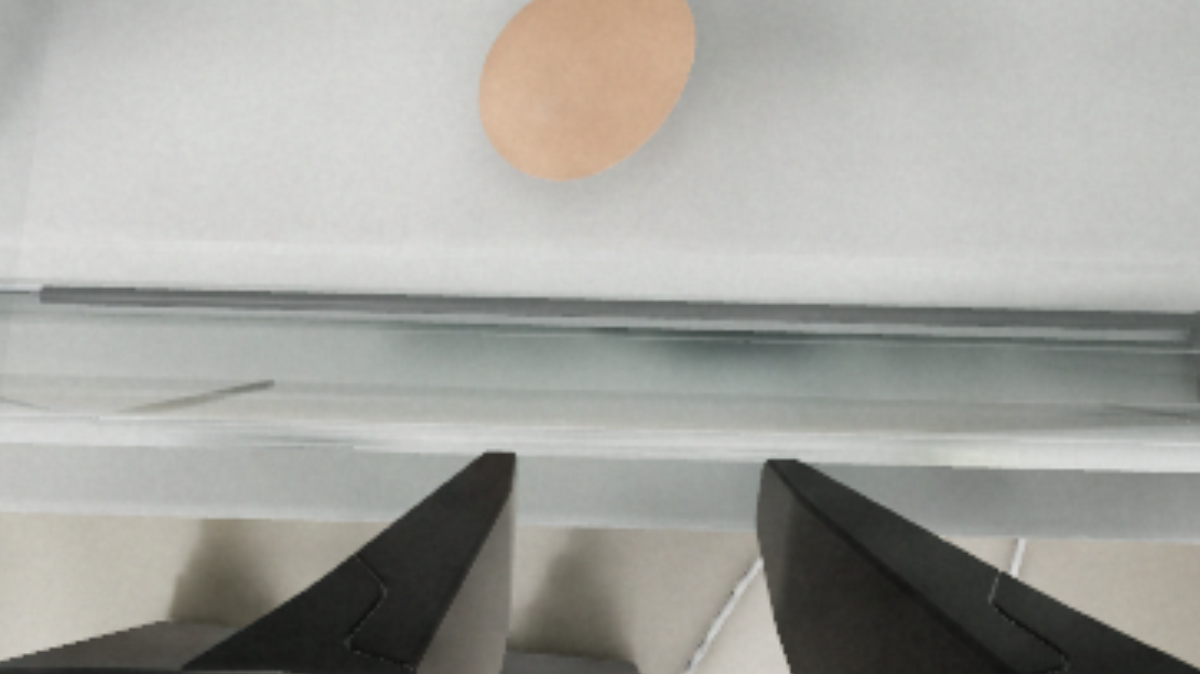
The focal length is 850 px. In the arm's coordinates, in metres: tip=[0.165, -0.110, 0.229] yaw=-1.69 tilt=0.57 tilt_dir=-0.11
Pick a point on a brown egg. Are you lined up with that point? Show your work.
Brown egg: at (570, 90)
Going straight down, the gripper lands at: (584, 510)
Gap right in the image ≈ -0.010 m
Gap up in the image ≈ 0.089 m
Image right, in the arm's axes = (cos(yaw), sin(yaw)) = (cos(-1.69), sin(-1.69)) = (-0.119, -0.993)
Image up, in the arm's axes = (-sin(yaw), cos(yaw)) = (0.993, -0.119)
Move = gap right × image right + gap up × image up = -0.010 × (-0.119, -0.993) + 0.089 × (0.993, -0.119) = (0.090, -0.001) m
New position = tip + move = (0.165, -0.110) + (0.090, -0.001) = (0.255, -0.111) m
Distance to move = √(0.090² + (-0.001)²) = 0.090 m
Lined up (within 0.02 m)? 0.090 ≥ 0.02, so no
